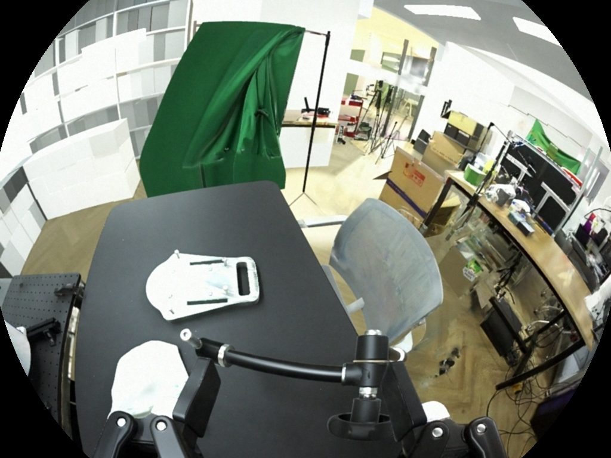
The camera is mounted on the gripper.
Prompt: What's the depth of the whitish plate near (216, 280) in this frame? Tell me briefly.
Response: Roughly 46.5 cm from the viewpoint.

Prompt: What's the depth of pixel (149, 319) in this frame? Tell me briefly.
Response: Roughly 37.2 cm from the viewpoint.

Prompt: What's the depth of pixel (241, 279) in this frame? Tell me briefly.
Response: Roughly 50.3 cm from the viewpoint.

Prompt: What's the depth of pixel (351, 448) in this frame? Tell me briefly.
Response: Roughly 24.7 cm from the viewpoint.

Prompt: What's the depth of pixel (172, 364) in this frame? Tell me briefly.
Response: Roughly 30.3 cm from the viewpoint.

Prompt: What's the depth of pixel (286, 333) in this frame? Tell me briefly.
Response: Roughly 42.1 cm from the viewpoint.

